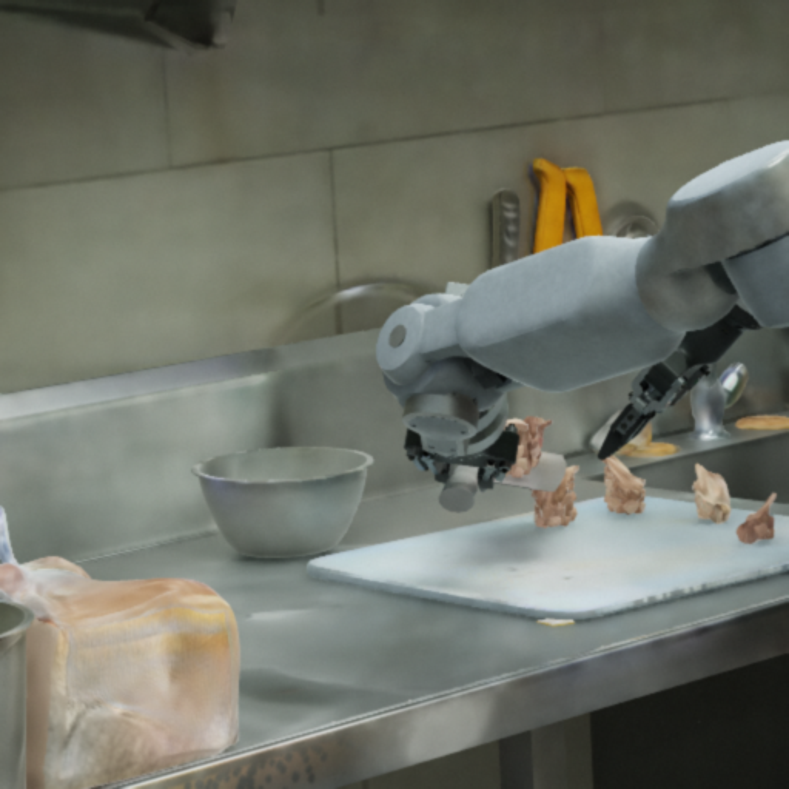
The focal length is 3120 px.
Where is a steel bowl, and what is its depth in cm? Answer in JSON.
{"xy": [253, 513], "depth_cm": 280.8}
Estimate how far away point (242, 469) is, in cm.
293.7
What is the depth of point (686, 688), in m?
3.084
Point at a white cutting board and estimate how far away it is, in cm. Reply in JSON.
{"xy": [672, 541], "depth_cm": 275.8}
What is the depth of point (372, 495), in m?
3.107
